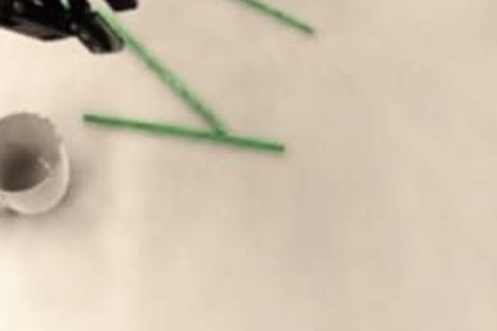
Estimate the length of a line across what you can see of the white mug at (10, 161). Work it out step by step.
Real size ≈ 10.2 cm
Edges: (0, 118), (23, 212)
Apparent size = √((23 − 0)² + (212 − 118)²) = 97 px
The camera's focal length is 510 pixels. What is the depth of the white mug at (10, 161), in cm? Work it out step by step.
Distance = focal length × real size / apparent size = 510 × 10.2 / 97 = 53.6 cm
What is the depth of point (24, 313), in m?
0.520
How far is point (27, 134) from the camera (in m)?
0.552
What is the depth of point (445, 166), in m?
0.631
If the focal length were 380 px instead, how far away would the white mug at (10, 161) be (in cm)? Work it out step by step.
Distance = focal length × real size / apparent size = 380 × 10.2 / 97 = 40.0 cm
